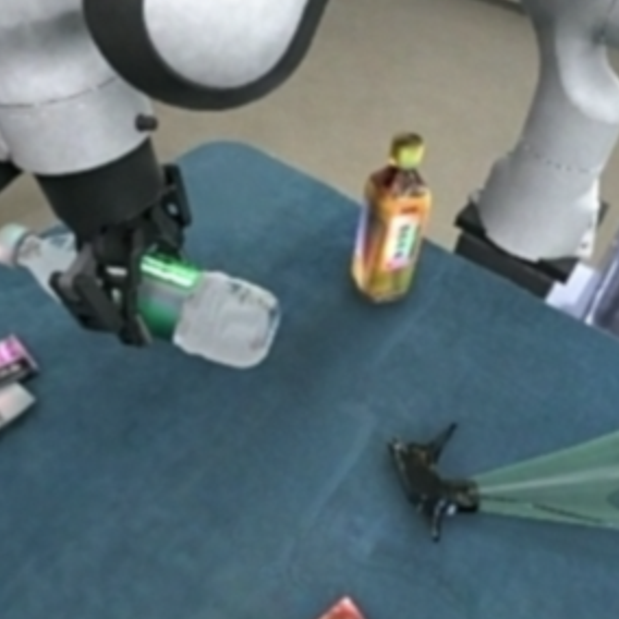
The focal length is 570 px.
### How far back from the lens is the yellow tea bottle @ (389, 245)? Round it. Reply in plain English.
About 60 cm from the camera.

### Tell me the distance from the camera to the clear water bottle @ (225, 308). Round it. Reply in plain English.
45 cm, roughly.

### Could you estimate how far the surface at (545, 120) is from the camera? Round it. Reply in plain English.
It's 61 cm away.

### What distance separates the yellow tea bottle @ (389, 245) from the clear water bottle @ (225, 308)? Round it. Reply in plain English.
22 cm or so.

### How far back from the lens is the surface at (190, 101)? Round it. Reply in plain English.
About 25 cm from the camera.

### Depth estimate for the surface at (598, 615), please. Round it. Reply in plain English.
Its depth is about 49 cm.

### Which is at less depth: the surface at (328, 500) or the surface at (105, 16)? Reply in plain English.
I'd say the surface at (105, 16).

